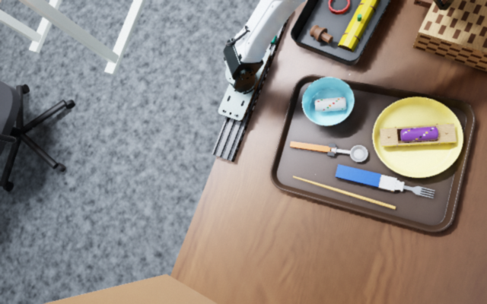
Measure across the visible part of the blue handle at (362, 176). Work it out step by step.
Real size ≈ 9.6 cm
Opposite edges: (336, 170), (379, 180)
Apparent size = √((379 - 336)² + (180 - 170)²) = 44 px
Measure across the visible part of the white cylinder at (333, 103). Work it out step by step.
Real size ≈ 7.2 cm
Opposite edges: (315, 105), (346, 103)
Apparent size = √((346 - 315)² + (105 - 103)²) = 31 px
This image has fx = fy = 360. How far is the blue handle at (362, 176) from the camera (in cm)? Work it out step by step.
Depth = focal length × real size / apparent size = 360 × 9.6 / 44 = 78.5 cm
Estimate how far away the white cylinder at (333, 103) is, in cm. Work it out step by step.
Depth = focal length × real size / apparent size = 360 × 7.2 / 31 = 83.6 cm
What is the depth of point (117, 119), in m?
1.950
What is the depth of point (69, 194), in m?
1.941
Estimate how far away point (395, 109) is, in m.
0.826
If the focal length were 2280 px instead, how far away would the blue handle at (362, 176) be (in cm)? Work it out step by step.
Depth = focal length × real size / apparent size = 2280 × 9.6 / 44 = 497.5 cm
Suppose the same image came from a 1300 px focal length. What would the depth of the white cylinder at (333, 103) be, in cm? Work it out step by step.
Depth = focal length × real size / apparent size = 1300 × 7.2 / 31 = 301.9 cm
